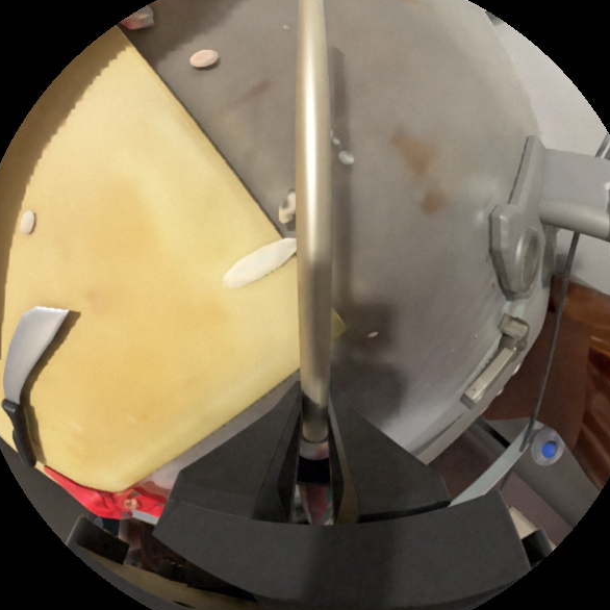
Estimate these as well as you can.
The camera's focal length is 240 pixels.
1. Tell me the distance from the viewpoint to the red cloth at [148, 501].
A) 24 centimeters
B) 17 centimeters
B) 17 centimeters
2. Estimate depth: the small metal hardware at [511, 331].
A) 28 centimeters
B) 42 centimeters
A) 28 centimeters
3. Identify the one closer to the camera: the grey clipping press at [512, 244] or the black handled curved knife at [52, 321].
A) the grey clipping press
B) the black handled curved knife
B) the black handled curved knife
4. In this picture, how far from the camera is the dark grey cable at [533, 416]?
A) 20 centimeters
B) 30 centimeters
B) 30 centimeters
5. How far away from the viewer does the honing steel at [311, 296] sit?
A) 8 centimeters
B) 14 centimeters
A) 8 centimeters
6. distance from camera to pixel [184, 373]?
A) 26 centimeters
B) 14 centimeters
B) 14 centimeters
